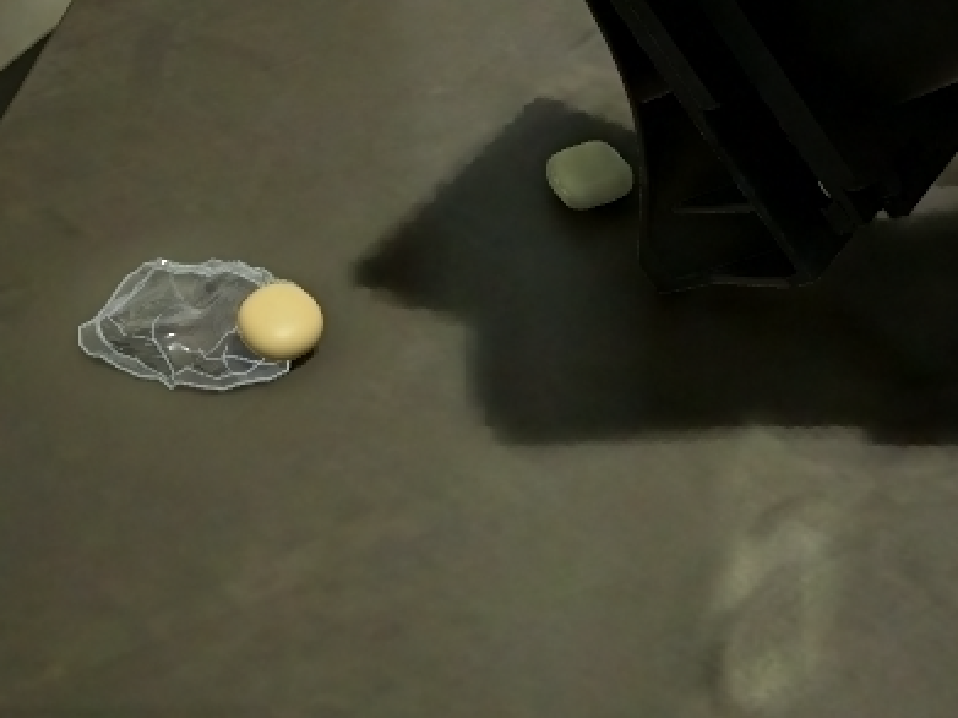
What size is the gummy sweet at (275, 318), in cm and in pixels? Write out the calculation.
Physical size ≈ 2.3 cm
Opposite edges: (251, 294), (308, 351)
Size in pixels = √((308 − 251)² + (351 − 294)²) = 81 px
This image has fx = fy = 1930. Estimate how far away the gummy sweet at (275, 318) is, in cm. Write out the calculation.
Distance from the camera = focal length × physical size / size in pixels = 1930 × 2.3 / 81 = 54.8 cm
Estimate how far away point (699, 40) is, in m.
0.461
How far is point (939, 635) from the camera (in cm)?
45.9
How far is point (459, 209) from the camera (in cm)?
57.9
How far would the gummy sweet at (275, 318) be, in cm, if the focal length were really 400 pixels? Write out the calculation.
Distance from the camera = focal length × physical size / size in pixels = 400 × 2.3 / 81 = 11.4 cm
